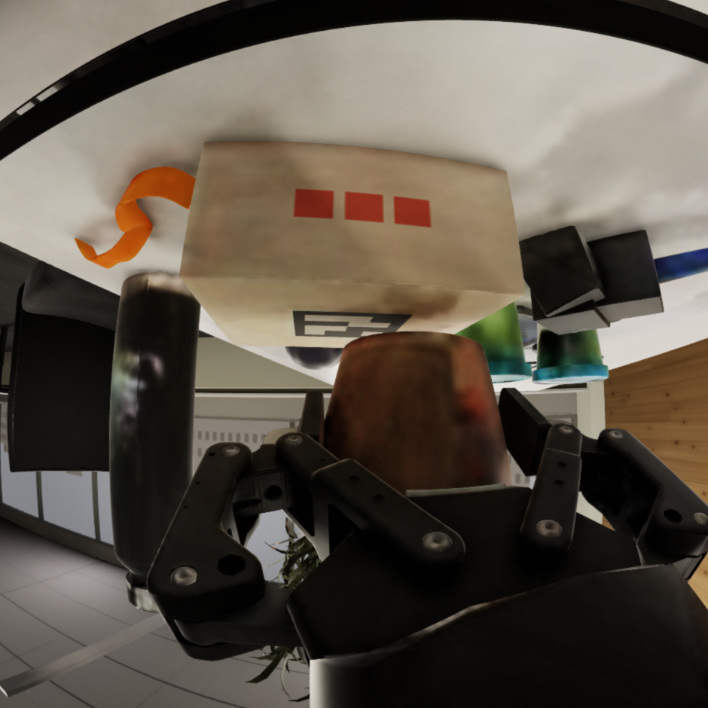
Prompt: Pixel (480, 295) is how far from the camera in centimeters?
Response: Approximately 14.9 cm.

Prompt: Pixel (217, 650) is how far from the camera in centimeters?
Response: Approximately 6.6 cm.

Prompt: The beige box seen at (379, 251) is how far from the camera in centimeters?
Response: Approximately 13.9 cm.

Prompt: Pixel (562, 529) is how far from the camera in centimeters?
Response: Approximately 7.0 cm.

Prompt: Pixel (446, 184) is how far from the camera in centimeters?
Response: Approximately 14.9 cm.

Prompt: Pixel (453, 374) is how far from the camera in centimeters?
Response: Approximately 13.9 cm.

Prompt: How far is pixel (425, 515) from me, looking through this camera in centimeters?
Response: 7.8 cm.

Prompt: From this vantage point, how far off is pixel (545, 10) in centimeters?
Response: Pixel (545, 10) sits about 7.8 cm away.

